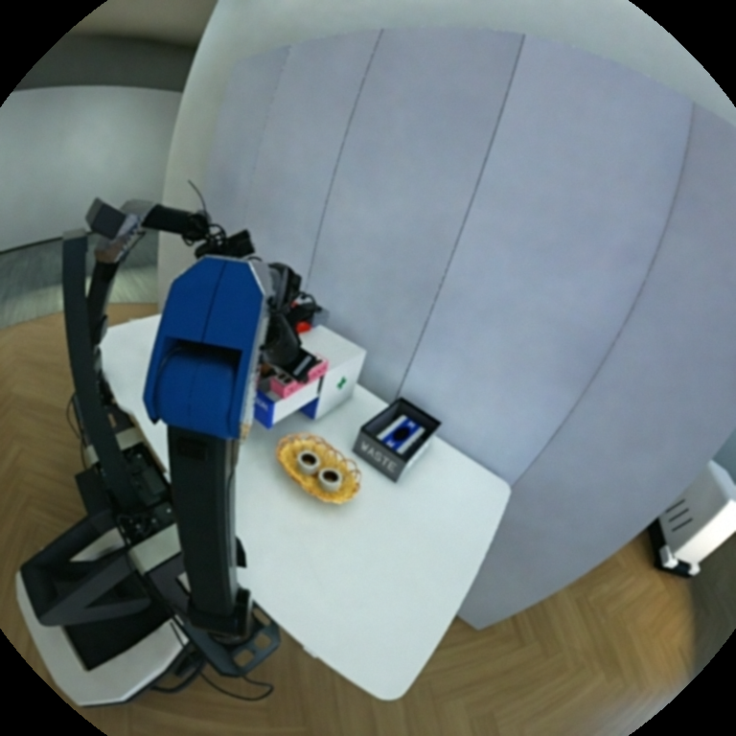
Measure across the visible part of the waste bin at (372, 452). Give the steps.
Actual size ≈ 14.3 cm
Edge pixels: (371, 418), (421, 455)
Size in pixels = √((421 - 371)² + (455 - 418)²) = 62 px
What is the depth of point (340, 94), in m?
0.643
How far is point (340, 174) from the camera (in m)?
0.737
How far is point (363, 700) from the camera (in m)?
0.633
